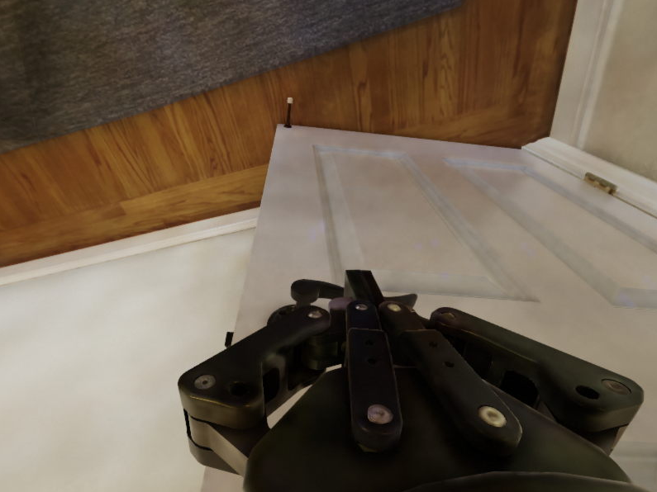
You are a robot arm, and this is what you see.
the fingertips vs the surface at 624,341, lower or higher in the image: higher
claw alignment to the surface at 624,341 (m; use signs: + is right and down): [+0.321, +0.132]
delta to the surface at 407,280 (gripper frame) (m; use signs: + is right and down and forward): [+0.107, +0.098, +0.224]
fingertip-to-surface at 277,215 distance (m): 0.366
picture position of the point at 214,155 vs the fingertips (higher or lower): higher
